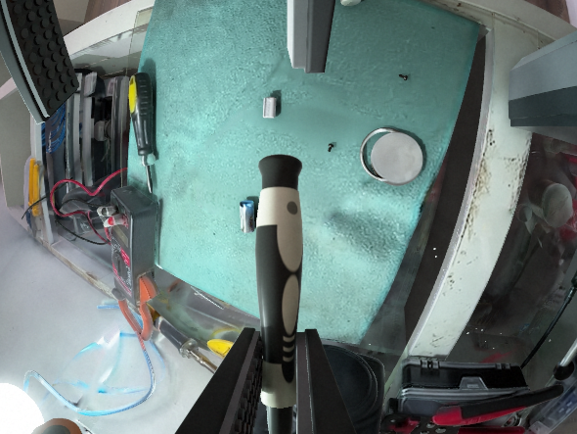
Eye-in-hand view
**What depth would a depth sensor at the camera report for the silver metal disc at column 396, row 164? Roughly is fine.**
18 cm

**what is distance of the surface at column 73, row 207 to the camera
Roughly is fine.**
36 cm

**Quick one: depth of the red wire stripper at column 403, row 420? Roughly is fine.**
17 cm

**Is the black case at column 446, row 377 in front of the surface at column 332, row 30, as seen from the camera?**
no

**Which is nearer in depth, the surface at column 377, row 429 or the surface at column 199, row 86?**
the surface at column 377, row 429

**How far does the surface at column 199, row 86 sit from the black case at column 446, row 377? Roughly is fine.**
36 cm

**I need the actual distance from the red wire stripper at column 403, row 420 to the silver metal disc at column 396, row 164, not the on-screen one. Roughly is fine.**
22 cm

**What is the depth value of the surface at column 260, row 304? Roughly is fine.**
9 cm

